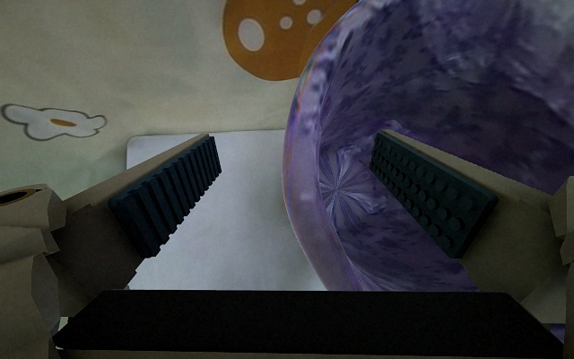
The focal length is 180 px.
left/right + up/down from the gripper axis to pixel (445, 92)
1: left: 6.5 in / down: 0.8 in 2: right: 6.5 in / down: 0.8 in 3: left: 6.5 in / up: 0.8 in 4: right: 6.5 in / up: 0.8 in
4
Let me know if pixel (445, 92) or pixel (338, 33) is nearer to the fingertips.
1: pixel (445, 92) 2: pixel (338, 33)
2
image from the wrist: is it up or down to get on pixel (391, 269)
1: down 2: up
1
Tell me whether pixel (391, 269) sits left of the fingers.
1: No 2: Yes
1
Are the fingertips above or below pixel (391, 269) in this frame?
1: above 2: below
1
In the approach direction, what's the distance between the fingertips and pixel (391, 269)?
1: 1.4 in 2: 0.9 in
1
